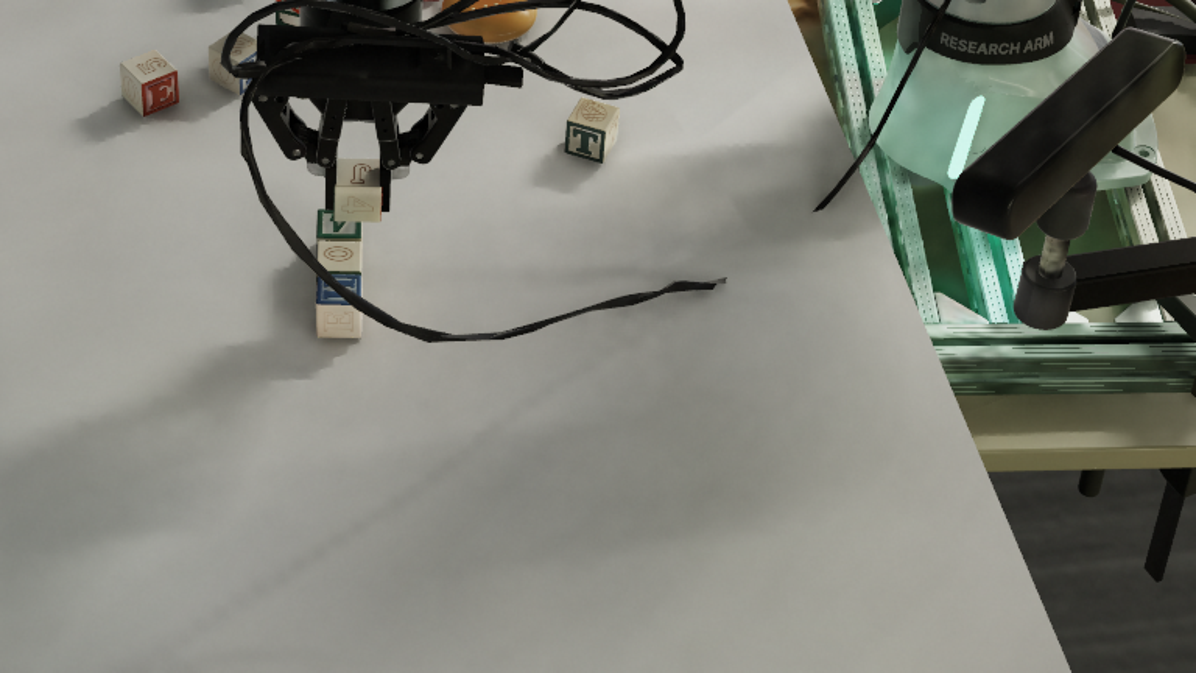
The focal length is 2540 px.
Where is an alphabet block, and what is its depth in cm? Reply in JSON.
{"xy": [352, 186], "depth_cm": 163.9}
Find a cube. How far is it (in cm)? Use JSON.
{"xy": [590, 133], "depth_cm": 180.3}
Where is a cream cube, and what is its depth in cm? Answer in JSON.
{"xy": [338, 254], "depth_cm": 168.4}
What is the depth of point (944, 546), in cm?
157.4
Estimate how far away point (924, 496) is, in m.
1.604
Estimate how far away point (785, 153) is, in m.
1.842
